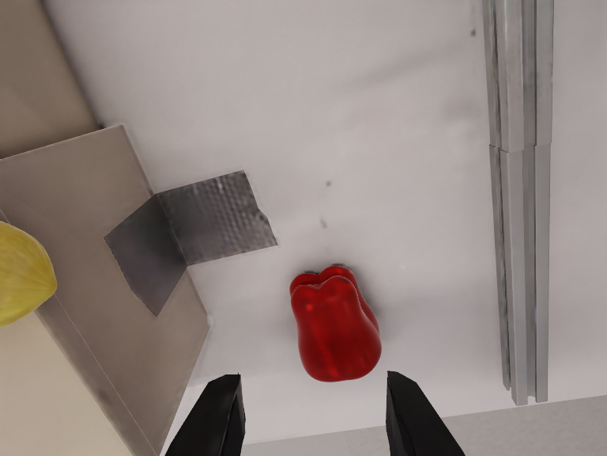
How far is it, along the gripper's heading, from the fingertips to the red bell pepper?
1) 2.5 inches
2) 4.3 inches

1)

In the gripper's own coordinates, how far up or down is point [230, 174] from its approach axis?
1) up by 2.5 inches
2) down by 2.5 inches

1)

Are you pointing at point [396, 108] closely enough that the miss is under 2 inches?
1) Yes
2) No

2)

In your own frame, how far and which ways do you need to move to touch point [224, 85]?
1) right by 1.7 inches, down by 4.3 inches and forward by 3.7 inches
2) left by 1.7 inches, up by 4.3 inches and forward by 3.7 inches
3) left by 1.7 inches, down by 4.3 inches and forward by 3.7 inches
4) right by 1.7 inches, up by 4.3 inches and forward by 3.7 inches

2)

Would the hand remain short of point [230, 174] following a 2.5 inches forward move along its axis?
1) No
2) Yes

2)

How far left or right of the fingertips is the red bell pepper?

Right by 0.4 inches.

How far must the jaws travel forward to reach the level of point [396, 108]?
1) 2.4 inches
2) 3.7 inches
3) 1.6 inches
4) 1.0 inches

2)

